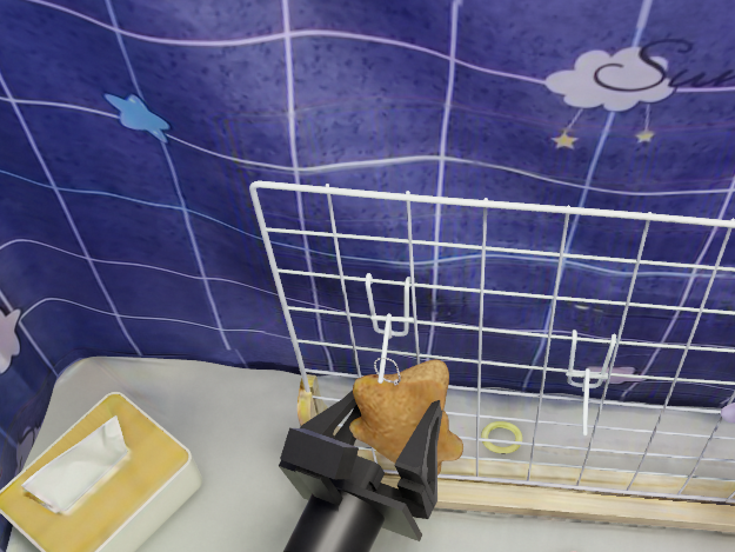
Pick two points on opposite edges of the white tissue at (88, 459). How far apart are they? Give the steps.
Actual span: about 9.7 cm
Edge pixels: (41, 499), (122, 432)
Span in pixels = sqrt((122 - 41)^2 + (499 - 432)^2) = 105 px
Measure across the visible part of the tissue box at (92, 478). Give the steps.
Actual span: about 15.6 cm
Edge pixels: (31, 538), (151, 421)
Span in pixels = sqrt((151 - 31)^2 + (538 - 421)^2) = 168 px
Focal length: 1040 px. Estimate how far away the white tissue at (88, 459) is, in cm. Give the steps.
Distance from the camera = focal length * actual span / span in pixels = 1040 * 9.7 / 105 = 96.1 cm
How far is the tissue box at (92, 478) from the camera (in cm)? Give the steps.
Distance from the camera = focal length * actual span / span in pixels = 1040 * 15.6 / 168 = 96.6 cm
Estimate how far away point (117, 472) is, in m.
1.011
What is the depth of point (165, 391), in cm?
112.5
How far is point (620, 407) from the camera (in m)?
1.117
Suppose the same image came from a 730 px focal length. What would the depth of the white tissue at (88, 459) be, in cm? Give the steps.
Distance from the camera = focal length * actual span / span in pixels = 730 * 9.7 / 105 = 67.4 cm
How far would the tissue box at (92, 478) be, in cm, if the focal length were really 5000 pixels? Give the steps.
Distance from the camera = focal length * actual span / span in pixels = 5000 * 15.6 / 168 = 464.3 cm
